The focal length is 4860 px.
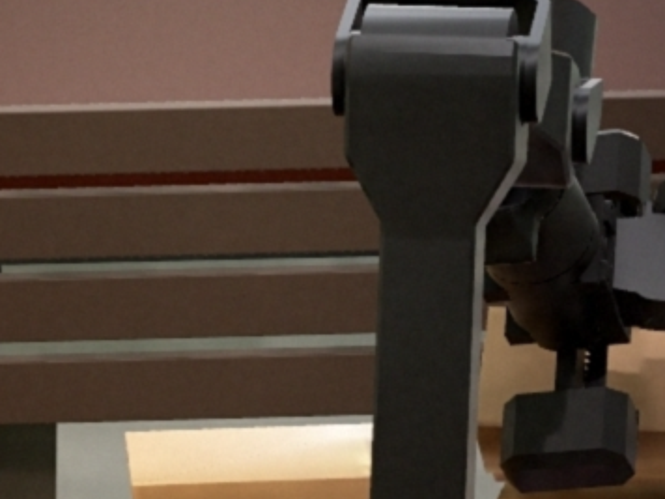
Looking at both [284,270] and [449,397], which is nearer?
[449,397]

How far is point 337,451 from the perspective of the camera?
2.329 m

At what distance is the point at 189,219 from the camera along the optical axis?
2.914 meters

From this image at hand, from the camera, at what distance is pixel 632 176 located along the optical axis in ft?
7.766

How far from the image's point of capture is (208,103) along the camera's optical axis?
114.29 inches

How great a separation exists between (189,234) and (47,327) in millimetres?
103

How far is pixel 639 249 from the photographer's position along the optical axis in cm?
230.5

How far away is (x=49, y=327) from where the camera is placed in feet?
9.604

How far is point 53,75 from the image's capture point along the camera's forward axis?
11.197 ft

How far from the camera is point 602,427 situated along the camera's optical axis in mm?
2292

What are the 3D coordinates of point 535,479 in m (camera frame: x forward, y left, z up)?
(2.306, -0.096, -0.109)

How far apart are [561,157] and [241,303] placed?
77.5 cm

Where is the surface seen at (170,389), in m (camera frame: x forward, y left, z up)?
(2.943, 0.098, -0.085)

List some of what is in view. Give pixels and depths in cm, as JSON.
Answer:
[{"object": "brown box", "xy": [288, 477], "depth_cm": 229.1}]

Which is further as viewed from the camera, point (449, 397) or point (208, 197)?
point (208, 197)

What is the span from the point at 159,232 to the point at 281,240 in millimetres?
73

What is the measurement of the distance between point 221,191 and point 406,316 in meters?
0.970
